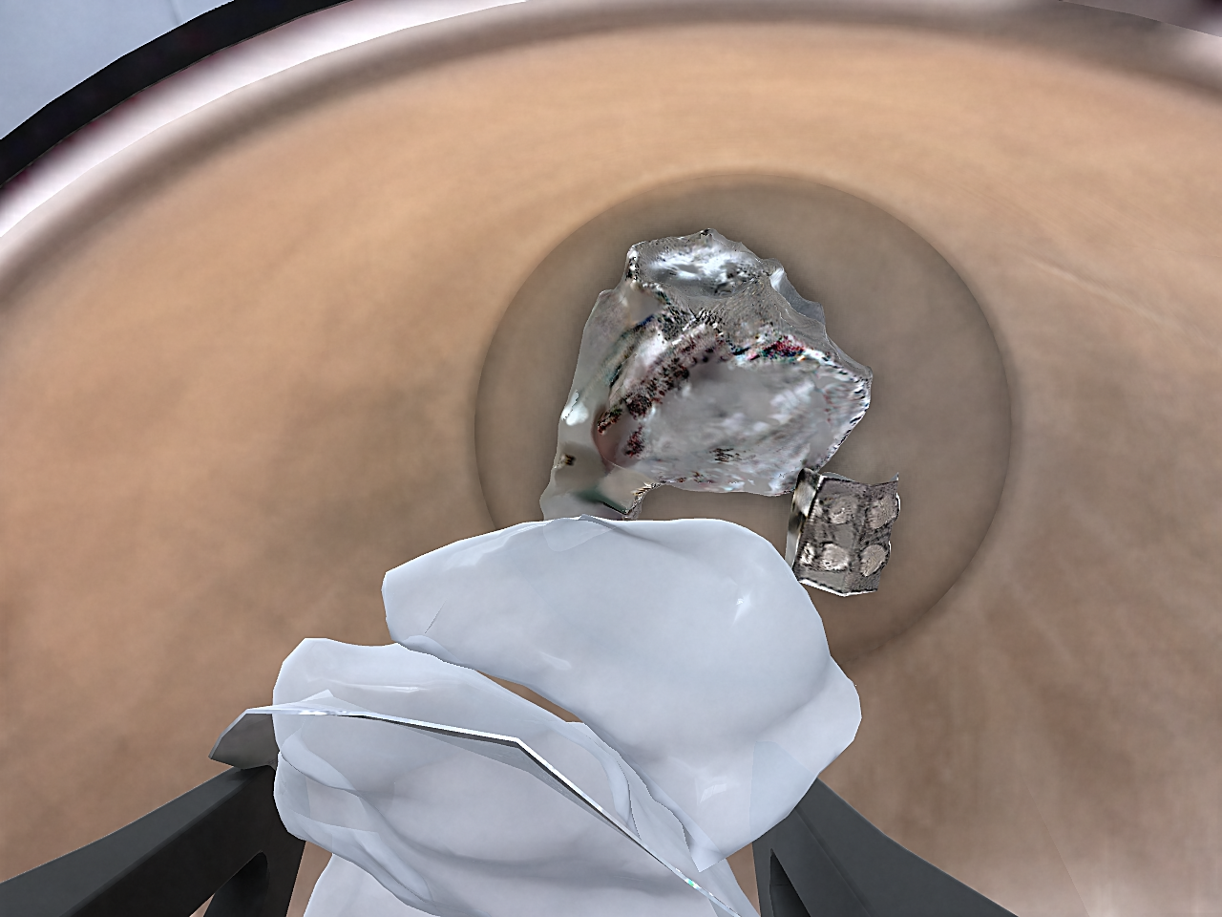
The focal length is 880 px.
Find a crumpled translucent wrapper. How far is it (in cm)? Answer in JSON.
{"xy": [659, 627], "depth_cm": 9.1}
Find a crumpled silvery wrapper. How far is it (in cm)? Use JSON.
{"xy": [677, 401], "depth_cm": 28.8}
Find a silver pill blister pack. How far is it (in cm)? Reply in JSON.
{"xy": [855, 546], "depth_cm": 29.9}
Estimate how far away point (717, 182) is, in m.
0.301
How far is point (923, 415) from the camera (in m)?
0.316
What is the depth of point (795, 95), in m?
0.116
